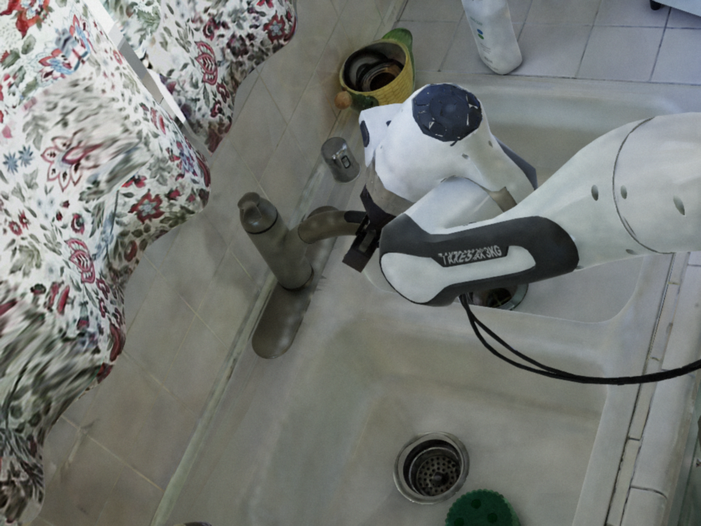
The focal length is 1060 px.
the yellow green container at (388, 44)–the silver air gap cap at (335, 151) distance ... 0.7 ft
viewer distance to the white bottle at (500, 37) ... 5.3 ft
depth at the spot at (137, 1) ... 3.8 ft
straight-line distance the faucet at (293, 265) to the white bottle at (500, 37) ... 1.6 ft
